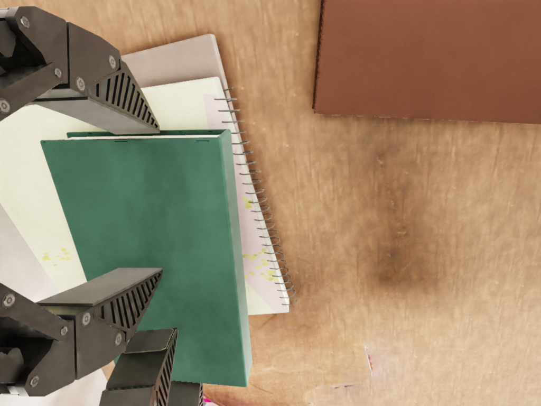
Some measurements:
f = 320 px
Along the viewing direction, how far away is the surface at (59,324)? Reply in plain English.
Answer:
Close to 0.108 m.
In three-dimensional space, how far apart are the surface at (339,377) and the surface at (295,340)? Reply in plain English.
Answer:
Somewhere around 0.073 m.
Give the depth of the surface at (367,231) relative to the camera. Reply in plain English.
Answer:
Somewhere near 0.282 m.
Find the distance between the surface at (483,71) and the camera. Reply in plain English.
Answer:
Approximately 0.202 m.
How far back from the lens is the surface at (0,200)? Reply in plain English.
Answer:
I'd estimate 0.256 m.
Measured from the camera, is the surface at (295,340) farther than the surface at (168,113)? True or false?
Answer:
true
